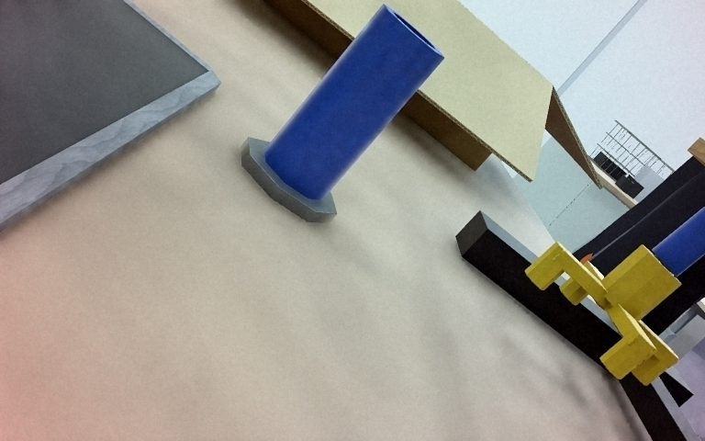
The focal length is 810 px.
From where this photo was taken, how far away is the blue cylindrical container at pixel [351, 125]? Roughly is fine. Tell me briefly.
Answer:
Roughly 0.32 metres from the viewpoint.
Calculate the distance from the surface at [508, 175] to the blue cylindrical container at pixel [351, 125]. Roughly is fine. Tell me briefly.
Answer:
Approximately 0.60 metres.
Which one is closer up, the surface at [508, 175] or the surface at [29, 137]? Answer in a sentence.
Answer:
The nearer one is the surface at [29, 137].
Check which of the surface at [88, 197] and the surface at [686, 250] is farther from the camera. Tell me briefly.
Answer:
Farther: the surface at [686, 250]
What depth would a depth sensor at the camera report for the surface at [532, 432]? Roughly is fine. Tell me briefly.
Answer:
Close to 0.32 metres.
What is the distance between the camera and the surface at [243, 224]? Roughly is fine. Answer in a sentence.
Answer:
That's 0.28 metres.
